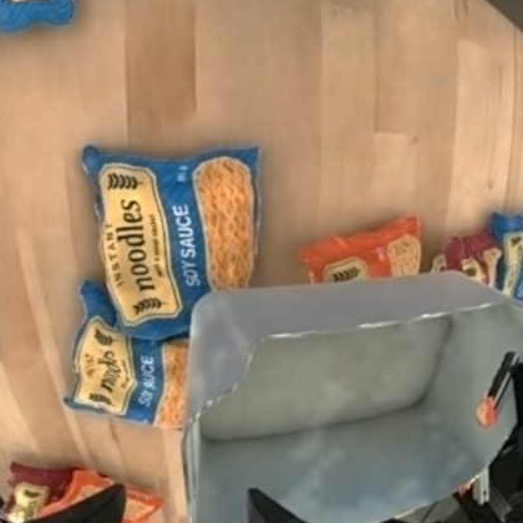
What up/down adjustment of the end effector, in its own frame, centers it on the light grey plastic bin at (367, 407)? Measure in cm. down 2.0cm
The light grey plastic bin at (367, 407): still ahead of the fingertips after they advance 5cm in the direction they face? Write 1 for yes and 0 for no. 1
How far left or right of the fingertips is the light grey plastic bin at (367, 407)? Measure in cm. right 12.3cm
